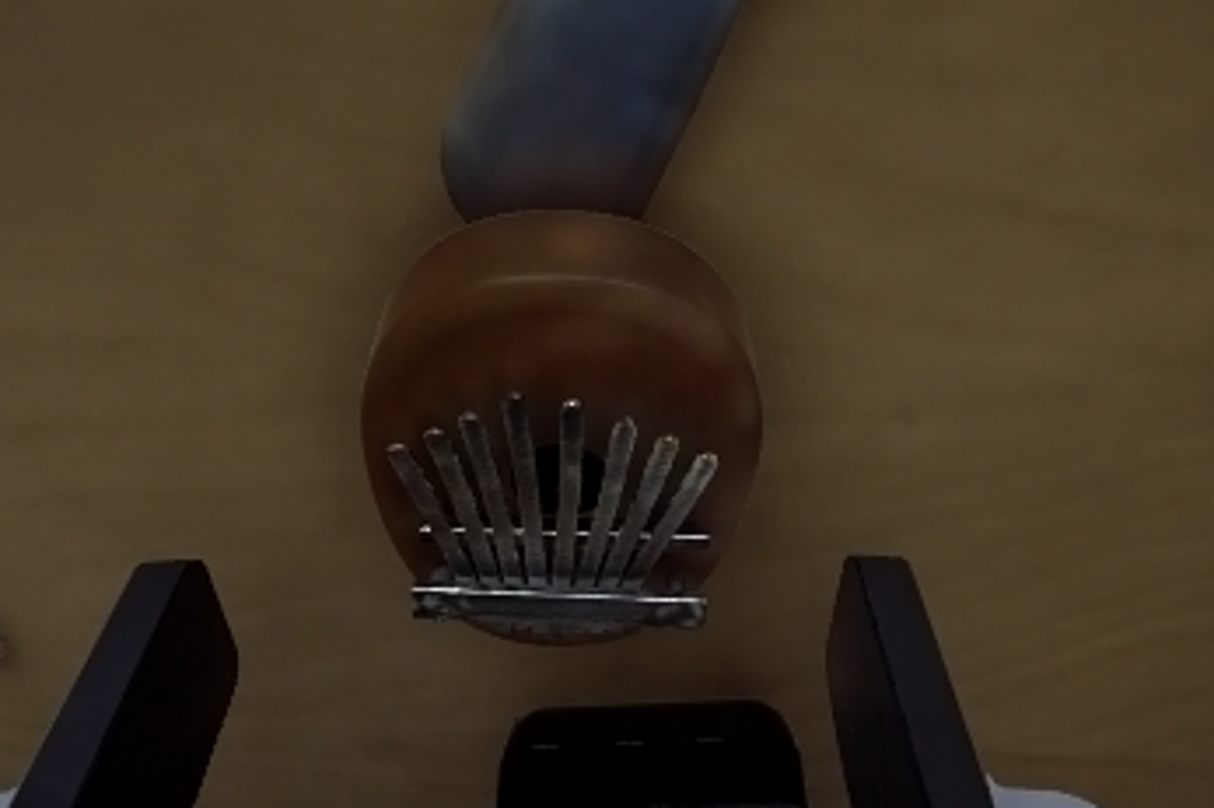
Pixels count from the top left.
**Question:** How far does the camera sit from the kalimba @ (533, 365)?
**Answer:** 10.8 cm

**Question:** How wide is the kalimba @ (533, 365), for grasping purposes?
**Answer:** 4.9 cm

